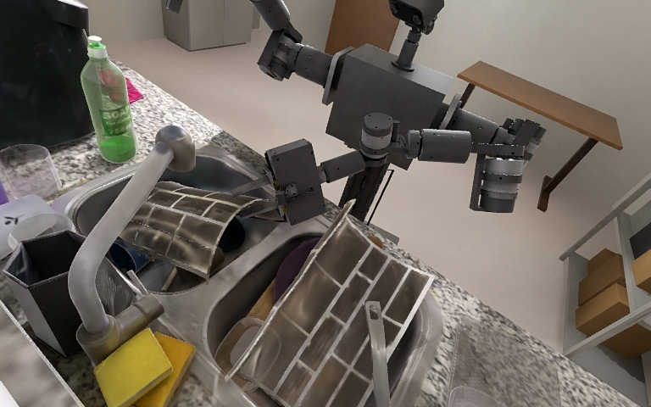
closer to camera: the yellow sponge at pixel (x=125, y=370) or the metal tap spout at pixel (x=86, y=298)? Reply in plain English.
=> Should be the metal tap spout.
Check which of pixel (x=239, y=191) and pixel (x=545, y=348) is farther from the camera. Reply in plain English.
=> Looks like pixel (x=545, y=348).
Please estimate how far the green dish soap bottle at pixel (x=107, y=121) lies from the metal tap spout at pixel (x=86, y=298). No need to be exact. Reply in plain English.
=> 50 centimetres or so.
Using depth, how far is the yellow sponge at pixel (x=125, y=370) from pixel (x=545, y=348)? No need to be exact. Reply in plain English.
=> ~81 centimetres
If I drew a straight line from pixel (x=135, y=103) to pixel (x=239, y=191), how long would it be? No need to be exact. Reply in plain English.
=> Roughly 67 centimetres.
